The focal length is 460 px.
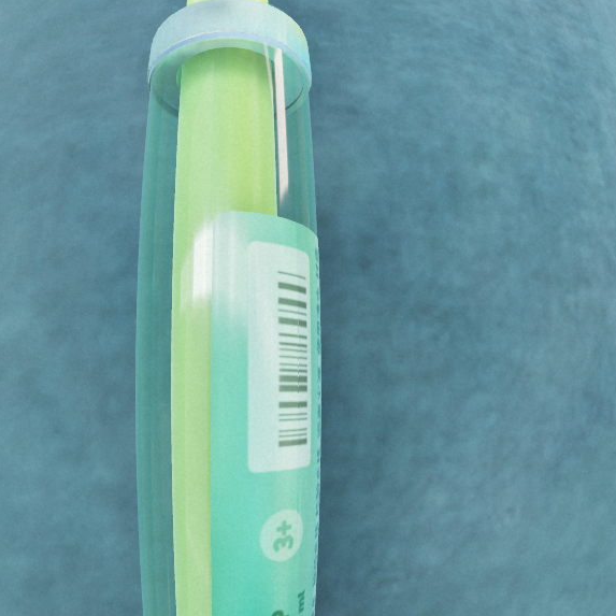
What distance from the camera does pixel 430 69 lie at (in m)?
0.137

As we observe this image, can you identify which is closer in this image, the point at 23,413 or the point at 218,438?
the point at 218,438

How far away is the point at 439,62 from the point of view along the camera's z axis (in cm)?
13.8

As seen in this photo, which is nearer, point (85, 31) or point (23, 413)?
point (23, 413)

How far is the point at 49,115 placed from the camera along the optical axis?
11.6cm

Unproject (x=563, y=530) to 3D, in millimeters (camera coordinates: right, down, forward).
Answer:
(84, 64, 119)

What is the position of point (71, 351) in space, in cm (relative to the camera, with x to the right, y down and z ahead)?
(-6.0, 0.9, 10.7)

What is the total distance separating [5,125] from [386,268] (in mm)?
120

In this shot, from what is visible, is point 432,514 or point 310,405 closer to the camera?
point 310,405

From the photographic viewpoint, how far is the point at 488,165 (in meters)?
0.133

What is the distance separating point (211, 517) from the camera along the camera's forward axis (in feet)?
0.172

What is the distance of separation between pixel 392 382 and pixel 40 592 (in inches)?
4.45

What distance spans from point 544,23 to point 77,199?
0.616 ft

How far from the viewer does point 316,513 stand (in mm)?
63

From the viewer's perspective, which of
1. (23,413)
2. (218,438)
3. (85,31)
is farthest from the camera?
(85,31)

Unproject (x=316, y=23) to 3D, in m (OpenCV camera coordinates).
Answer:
(0.006, -0.094, 0.134)

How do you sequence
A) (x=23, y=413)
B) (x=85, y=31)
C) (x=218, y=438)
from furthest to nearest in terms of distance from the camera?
(x=85, y=31)
(x=23, y=413)
(x=218, y=438)

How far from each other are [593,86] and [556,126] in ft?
0.128

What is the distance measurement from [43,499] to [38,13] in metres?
0.161

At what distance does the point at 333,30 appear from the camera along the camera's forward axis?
134mm

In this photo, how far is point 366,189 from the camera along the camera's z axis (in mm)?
125

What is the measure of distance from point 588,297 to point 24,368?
16.8cm

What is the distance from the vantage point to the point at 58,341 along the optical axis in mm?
106
